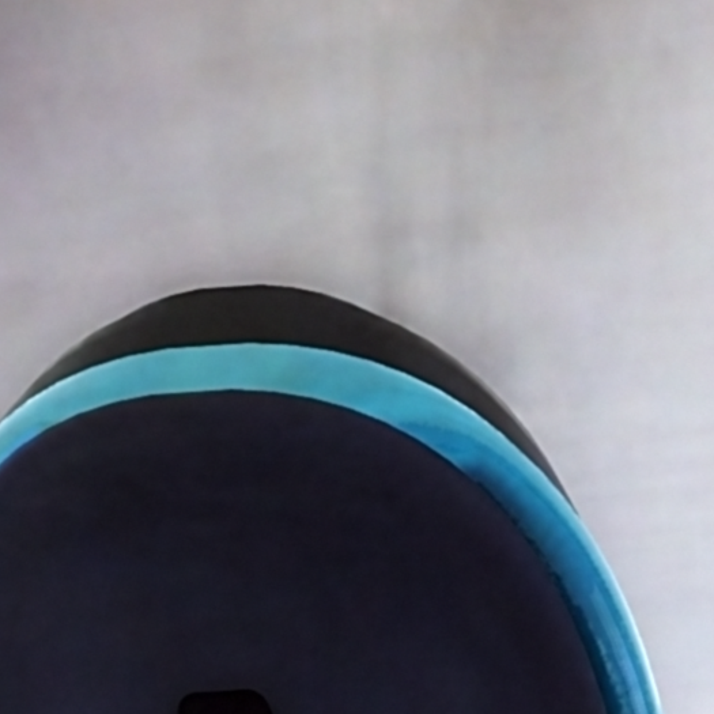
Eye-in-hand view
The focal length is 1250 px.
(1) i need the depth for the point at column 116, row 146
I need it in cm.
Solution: Approximately 12.9 cm.
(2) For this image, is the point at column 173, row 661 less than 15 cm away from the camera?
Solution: yes
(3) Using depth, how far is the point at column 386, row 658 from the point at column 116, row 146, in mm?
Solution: They're about 73 mm apart.
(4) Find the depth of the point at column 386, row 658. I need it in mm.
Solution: The depth is 74 mm.
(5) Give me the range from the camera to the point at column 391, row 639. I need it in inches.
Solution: Approximately 2.9 in.
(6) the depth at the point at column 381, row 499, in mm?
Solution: Looks like 73 mm.
